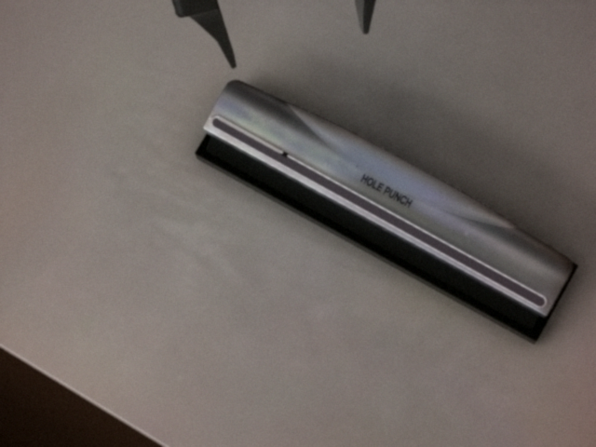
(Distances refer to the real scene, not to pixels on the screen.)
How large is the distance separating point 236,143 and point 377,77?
114mm

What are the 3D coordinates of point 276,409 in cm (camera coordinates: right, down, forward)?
(-1.4, 11.8, 107.6)

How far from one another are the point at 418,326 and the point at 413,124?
0.445 feet

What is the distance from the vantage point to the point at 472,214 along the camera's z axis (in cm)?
105.5

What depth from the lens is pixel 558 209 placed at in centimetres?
110.0

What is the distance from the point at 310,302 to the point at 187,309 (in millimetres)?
80

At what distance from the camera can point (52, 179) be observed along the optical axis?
111.9cm

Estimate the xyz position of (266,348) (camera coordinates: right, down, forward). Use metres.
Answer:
(-0.020, 0.081, 1.086)

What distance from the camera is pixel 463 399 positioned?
107.3 cm

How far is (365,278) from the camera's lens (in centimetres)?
109.4

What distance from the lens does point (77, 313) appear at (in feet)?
3.597

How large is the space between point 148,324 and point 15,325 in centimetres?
8.7

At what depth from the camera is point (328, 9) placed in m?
1.139

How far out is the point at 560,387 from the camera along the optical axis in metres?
1.072

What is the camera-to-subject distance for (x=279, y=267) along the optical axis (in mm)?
1098

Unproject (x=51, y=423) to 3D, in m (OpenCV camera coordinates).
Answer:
(-0.269, 0.218, 1.846)

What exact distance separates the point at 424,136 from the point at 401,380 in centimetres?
16.3

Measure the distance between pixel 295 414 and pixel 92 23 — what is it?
300 mm
